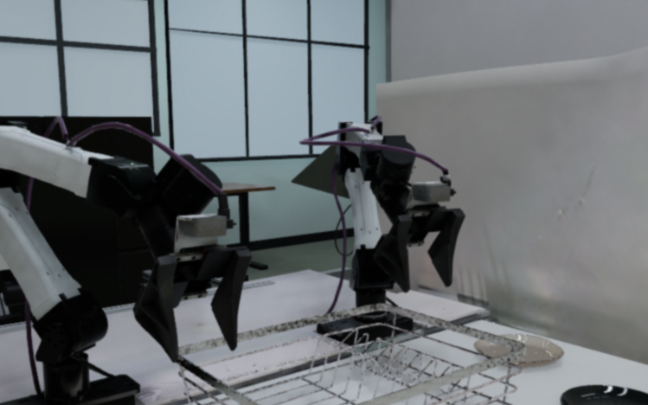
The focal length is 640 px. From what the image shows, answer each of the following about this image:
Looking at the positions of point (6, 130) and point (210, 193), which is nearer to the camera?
point (210, 193)

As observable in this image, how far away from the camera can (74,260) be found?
2070mm

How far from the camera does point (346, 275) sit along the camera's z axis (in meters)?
1.938

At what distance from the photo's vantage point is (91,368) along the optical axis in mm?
943

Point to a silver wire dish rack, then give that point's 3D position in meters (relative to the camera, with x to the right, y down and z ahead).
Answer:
[194,369], at (-0.167, 0.215, 0.823)

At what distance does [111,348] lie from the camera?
122.6 centimetres

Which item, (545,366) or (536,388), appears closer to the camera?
(536,388)

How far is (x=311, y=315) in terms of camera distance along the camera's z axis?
1425mm

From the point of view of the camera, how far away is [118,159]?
88.2 centimetres

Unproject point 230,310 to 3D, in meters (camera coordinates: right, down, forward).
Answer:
(-0.119, 0.137, 0.812)

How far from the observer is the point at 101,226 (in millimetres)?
2117

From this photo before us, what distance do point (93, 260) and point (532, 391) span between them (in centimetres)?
154.8

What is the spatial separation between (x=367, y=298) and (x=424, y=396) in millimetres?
316

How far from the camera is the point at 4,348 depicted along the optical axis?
1236mm

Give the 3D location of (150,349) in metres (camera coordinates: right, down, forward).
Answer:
(-0.330, 0.280, 1.218)

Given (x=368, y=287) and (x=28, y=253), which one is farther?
(x=368, y=287)

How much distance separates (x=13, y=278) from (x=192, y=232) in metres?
0.838

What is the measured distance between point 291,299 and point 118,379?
1.994ft
